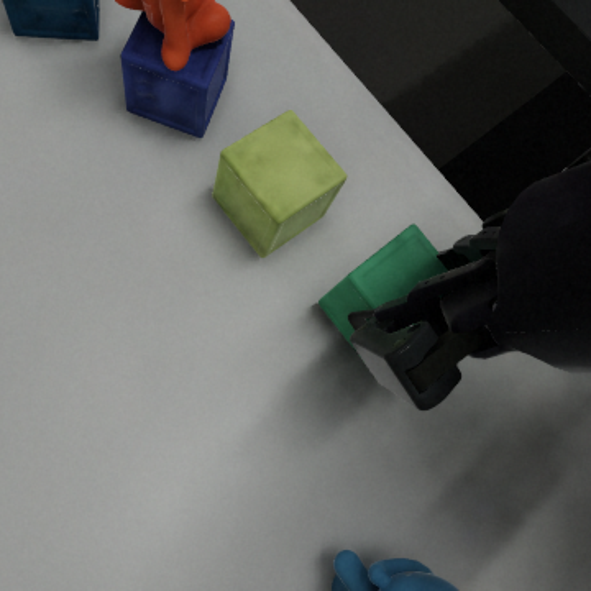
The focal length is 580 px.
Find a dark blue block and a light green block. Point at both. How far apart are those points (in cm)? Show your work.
Dark blue block: pixel (179, 102), depth ≈ 35.6 cm
Light green block: pixel (286, 163), depth ≈ 33.0 cm
Gap in the image plane ≈ 7.9 cm
Depth gap = 35.6 − 33.0 = 2.6 cm
Distance = √(gap in the image plane² + depth gap²) = √(7.9² + 2.6²) = 8.3 cm
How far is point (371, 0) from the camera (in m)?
1.274
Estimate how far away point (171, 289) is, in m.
0.349
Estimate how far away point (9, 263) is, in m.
0.334
